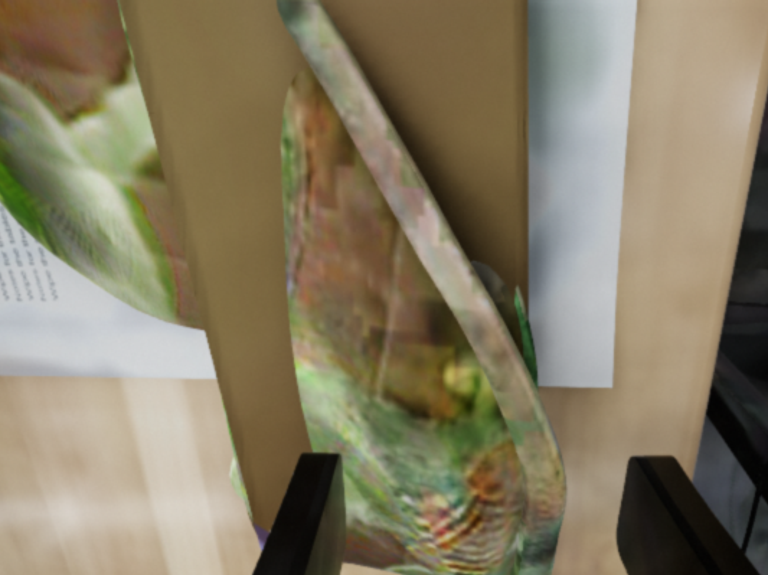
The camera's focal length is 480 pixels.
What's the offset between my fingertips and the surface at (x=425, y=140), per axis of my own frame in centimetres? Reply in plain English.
The fingertips will meet the surface at (x=425, y=140) after a gripper-frame move of 1.1 cm left, 6.1 cm up and 2.9 cm forward.
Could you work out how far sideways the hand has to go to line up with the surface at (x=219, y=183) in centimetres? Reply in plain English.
The lateral offset of the surface at (x=219, y=183) from the gripper fingertips is 5.0 cm left.
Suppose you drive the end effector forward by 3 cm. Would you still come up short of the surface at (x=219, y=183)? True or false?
false
